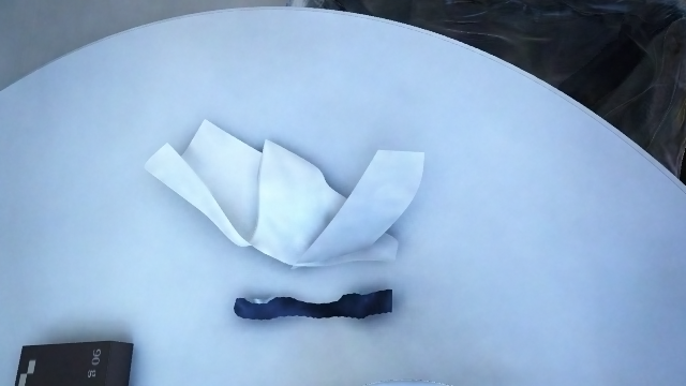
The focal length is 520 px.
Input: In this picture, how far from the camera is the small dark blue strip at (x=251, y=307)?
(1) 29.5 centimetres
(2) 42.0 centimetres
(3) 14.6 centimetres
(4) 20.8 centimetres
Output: 1
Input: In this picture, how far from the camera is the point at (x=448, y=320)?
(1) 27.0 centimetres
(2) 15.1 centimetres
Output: 1
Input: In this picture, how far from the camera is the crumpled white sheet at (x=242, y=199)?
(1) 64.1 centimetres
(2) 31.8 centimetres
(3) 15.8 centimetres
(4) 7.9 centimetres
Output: 2
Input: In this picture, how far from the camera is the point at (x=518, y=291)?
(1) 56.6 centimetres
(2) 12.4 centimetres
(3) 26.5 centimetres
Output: 3
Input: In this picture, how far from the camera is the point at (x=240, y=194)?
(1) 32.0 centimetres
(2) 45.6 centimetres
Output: 1
